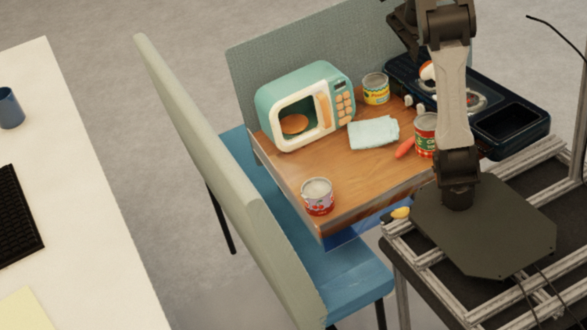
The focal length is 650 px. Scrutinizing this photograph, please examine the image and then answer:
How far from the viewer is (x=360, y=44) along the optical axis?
1683mm

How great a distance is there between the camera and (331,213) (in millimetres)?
1407

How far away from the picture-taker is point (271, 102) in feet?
4.932

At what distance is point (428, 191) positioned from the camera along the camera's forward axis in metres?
1.320

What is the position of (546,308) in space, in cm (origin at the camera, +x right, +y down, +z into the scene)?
(44.4, 25.1, 113.9)

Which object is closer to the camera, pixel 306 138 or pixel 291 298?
pixel 291 298

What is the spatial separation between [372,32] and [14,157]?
0.999 metres

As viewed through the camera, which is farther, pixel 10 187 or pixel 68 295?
pixel 10 187

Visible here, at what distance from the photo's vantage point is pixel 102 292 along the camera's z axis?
51.77 inches

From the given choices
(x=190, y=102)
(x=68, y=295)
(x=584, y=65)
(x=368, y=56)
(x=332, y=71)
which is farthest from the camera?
(x=368, y=56)

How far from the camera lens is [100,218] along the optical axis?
1483mm

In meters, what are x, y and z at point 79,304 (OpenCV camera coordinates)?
(-0.428, 0.279, 1.301)

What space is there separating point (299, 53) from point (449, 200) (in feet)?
1.884

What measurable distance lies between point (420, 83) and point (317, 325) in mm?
637

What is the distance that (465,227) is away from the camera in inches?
48.36

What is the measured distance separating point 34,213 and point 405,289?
0.882 metres

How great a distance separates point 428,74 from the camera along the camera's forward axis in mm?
1587
